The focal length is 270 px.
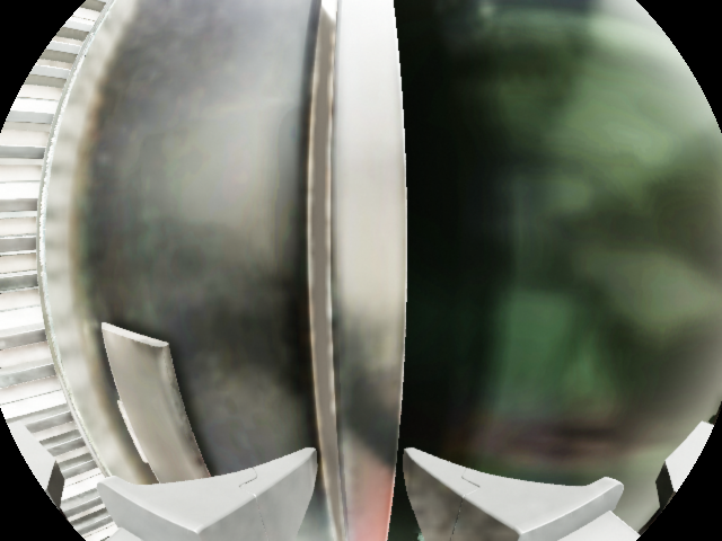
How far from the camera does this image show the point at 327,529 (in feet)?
0.404

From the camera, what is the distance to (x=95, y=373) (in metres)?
0.080

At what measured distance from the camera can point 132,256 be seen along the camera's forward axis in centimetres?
8.5

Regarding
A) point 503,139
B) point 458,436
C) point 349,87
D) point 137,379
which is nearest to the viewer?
point 349,87

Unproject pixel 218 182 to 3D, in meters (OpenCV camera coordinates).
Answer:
(-0.058, -0.036, 0.094)

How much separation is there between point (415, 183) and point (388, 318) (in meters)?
0.089

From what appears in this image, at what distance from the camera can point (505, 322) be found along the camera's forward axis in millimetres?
116

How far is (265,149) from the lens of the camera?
98 mm

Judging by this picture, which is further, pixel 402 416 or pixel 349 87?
pixel 402 416

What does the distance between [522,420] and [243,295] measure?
155 mm

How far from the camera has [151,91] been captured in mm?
78

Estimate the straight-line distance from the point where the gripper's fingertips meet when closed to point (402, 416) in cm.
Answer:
6.7

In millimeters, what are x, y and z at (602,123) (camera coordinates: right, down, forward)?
(121, -73, 78)

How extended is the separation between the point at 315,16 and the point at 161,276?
0.150 meters

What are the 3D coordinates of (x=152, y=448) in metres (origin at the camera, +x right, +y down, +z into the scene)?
(-0.104, 0.089, 0.082)

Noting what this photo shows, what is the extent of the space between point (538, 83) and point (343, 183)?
0.127 meters

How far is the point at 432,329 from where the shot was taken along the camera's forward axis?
0.442ft

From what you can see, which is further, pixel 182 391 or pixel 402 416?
pixel 402 416

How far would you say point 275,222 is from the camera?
103 mm

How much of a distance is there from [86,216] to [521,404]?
237mm

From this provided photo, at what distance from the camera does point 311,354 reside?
0.107 m

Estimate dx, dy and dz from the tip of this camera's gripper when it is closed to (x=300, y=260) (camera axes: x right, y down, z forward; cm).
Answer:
(-2.4, -7.8, 1.8)

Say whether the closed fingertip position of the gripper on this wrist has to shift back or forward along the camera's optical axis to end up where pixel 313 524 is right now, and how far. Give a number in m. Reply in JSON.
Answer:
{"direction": "forward", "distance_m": 0.033}

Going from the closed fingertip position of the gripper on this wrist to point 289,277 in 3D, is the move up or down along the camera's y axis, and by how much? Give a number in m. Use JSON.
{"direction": "up", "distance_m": 0.071}

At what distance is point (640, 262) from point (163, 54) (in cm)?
25.7

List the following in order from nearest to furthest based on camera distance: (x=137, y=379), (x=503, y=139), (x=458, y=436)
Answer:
(x=137, y=379), (x=503, y=139), (x=458, y=436)

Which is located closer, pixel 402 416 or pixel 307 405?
pixel 307 405
